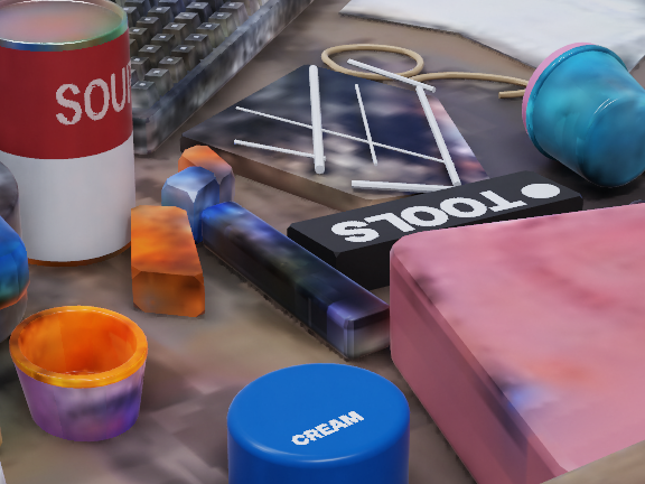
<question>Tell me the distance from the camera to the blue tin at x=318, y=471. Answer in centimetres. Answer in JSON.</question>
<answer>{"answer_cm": 55.2}</answer>
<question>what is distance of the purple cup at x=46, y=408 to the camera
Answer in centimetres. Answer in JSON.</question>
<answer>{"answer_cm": 61.3}</answer>
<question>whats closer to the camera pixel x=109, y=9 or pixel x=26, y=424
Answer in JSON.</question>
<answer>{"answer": "pixel x=26, y=424"}</answer>
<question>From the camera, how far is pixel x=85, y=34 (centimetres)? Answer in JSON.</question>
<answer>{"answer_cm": 71.2}</answer>
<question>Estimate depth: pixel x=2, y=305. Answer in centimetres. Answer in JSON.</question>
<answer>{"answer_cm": 59.5}</answer>
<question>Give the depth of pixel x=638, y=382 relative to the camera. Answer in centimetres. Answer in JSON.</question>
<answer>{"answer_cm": 55.5}</answer>
